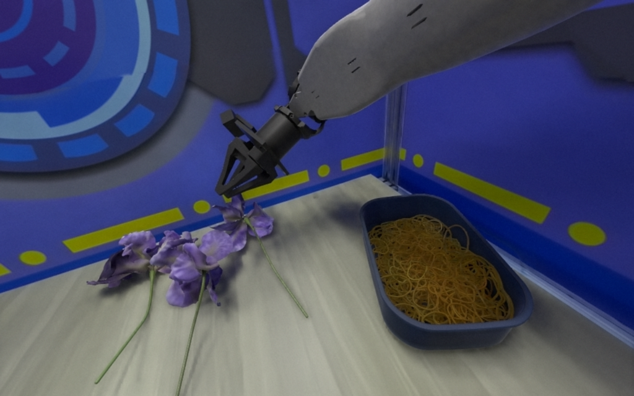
Which is closer to the camera if you compare the dark blue container seen at 393,317 and the purple iris seen at 186,257?

The dark blue container

How far off is point 359,235 from whoever took this picture?

443 millimetres

Please identify which of point 273,80 and point 562,65 is nearest the camera.

Point 562,65

Point 606,50 — depth?

246 millimetres

Between the purple iris seen at 186,257 and point 142,279, what's the distance?

210 millimetres

Depth to point 142,279, please.

420 millimetres

